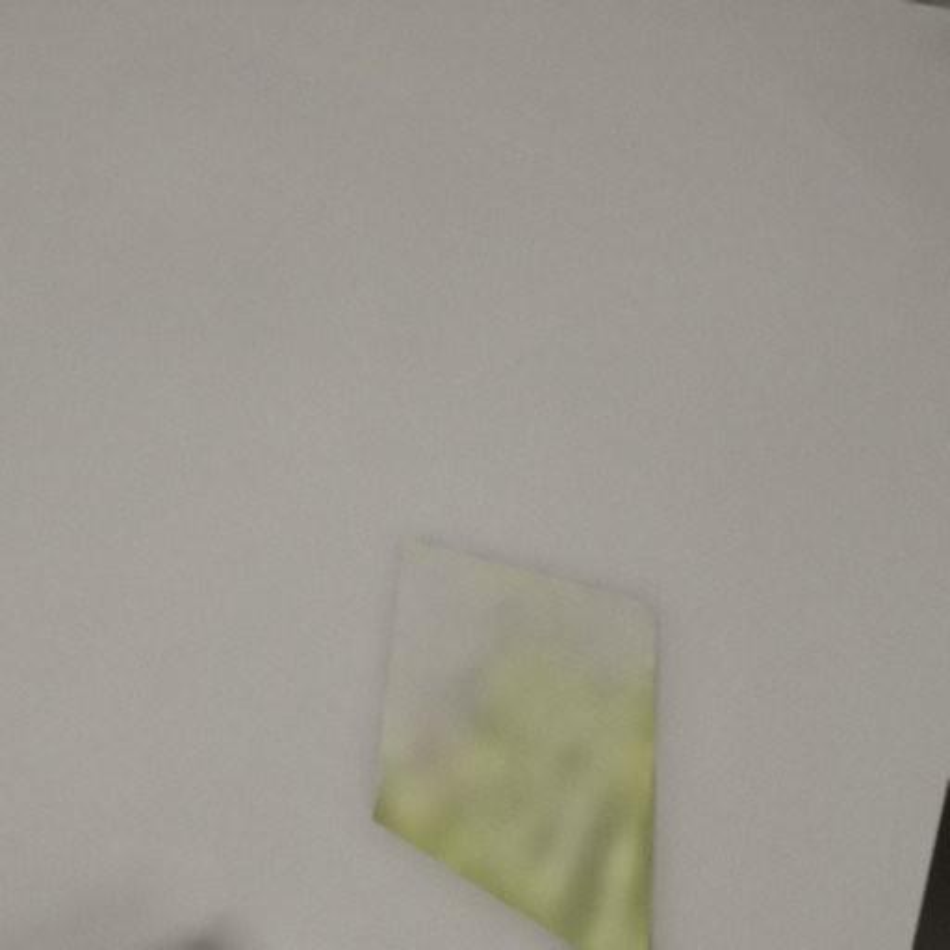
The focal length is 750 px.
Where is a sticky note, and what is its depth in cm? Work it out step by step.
Position in the image: (526, 822)
Opposite edges: (507, 905), (545, 575)
Size in pixels = sqrt((545 - 507)^2 + (905 - 575)^2) = 332 px
Actual size ≈ 8.3 cm
Depth = focal length * actual size / size in pixels = 750 * 8.3 / 332 = 18.8 cm
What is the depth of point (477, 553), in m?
0.23
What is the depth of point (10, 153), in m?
0.37
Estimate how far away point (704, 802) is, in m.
0.18
